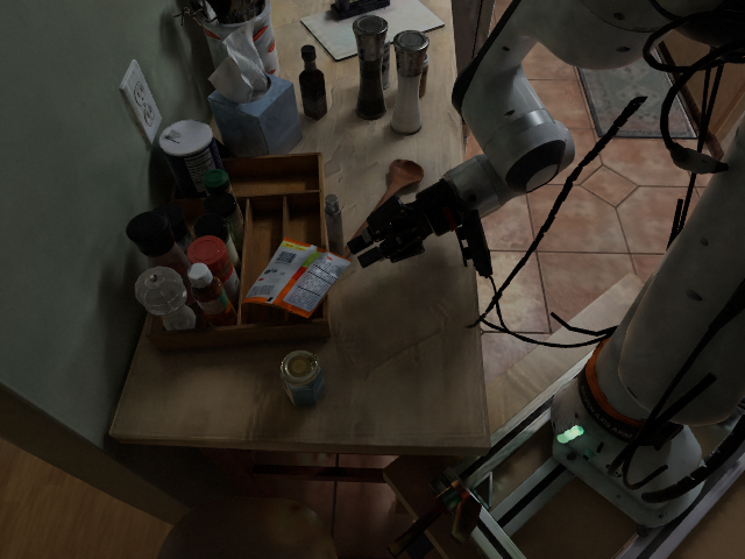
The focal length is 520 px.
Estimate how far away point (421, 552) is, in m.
1.359
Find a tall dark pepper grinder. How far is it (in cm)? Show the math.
Position in the image: (370, 40)
Edges: (370, 15), (370, 120)
Apparent span = 120 - 15 = 105 px
Actual span ≈ 20.0 cm
Distance from the camera = focal length * actual span / apparent span = 520 * 20.0 / 105 = 99.0 cm
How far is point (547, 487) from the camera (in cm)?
73.6
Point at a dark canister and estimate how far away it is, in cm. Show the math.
Position in the image: (186, 139)
Edges: (170, 168), (217, 148)
Apparent span = sqrt((217 - 170)^2 + (168 - 148)^2) = 51 px
Actual span ≈ 8.4 cm
Distance from the camera = focal length * actual span / apparent span = 520 * 8.4 / 51 = 85.6 cm
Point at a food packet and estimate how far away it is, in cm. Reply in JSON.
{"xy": [299, 264], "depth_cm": 79.3}
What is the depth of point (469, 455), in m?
0.744
